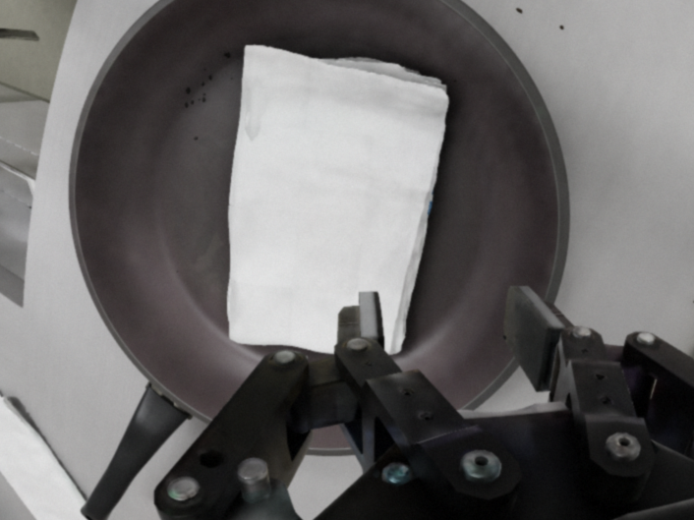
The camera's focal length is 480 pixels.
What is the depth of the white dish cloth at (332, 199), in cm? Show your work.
Actual size ≈ 18.9 cm
Edge pixels: (316, 351), (348, 58)
Size in the image = √((348 - 316)² + (351 - 58)²) = 295 px
Distance from the camera = focal length × actual size / size in the image = 480 × 18.9 / 295 = 30.8 cm
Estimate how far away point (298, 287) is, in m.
0.303
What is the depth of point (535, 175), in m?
0.252
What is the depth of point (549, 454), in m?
0.080
